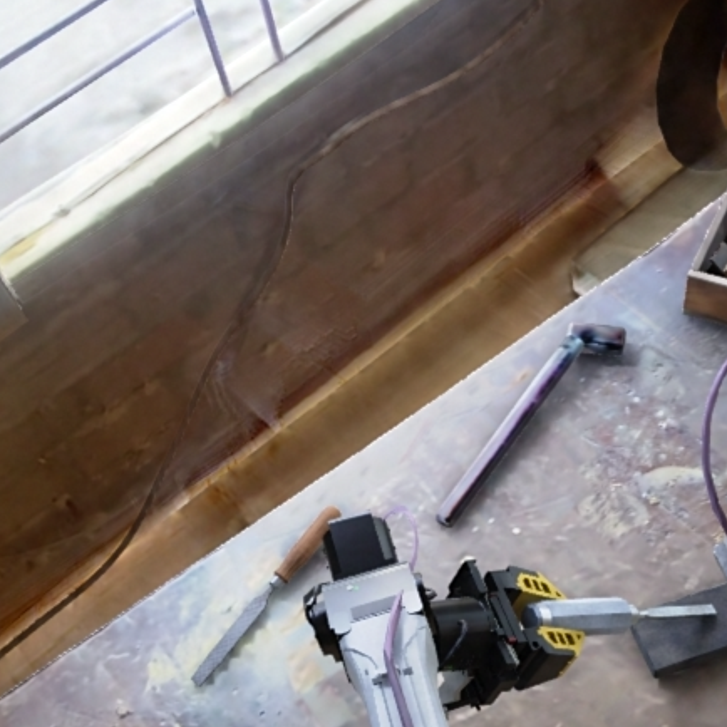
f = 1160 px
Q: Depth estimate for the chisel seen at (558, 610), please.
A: About 0.96m.
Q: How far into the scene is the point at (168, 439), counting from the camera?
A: About 1.92m.
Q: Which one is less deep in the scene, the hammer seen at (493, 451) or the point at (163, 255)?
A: The hammer seen at (493, 451).
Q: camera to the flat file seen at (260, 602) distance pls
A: About 1.14m.
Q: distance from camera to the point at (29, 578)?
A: About 1.89m.
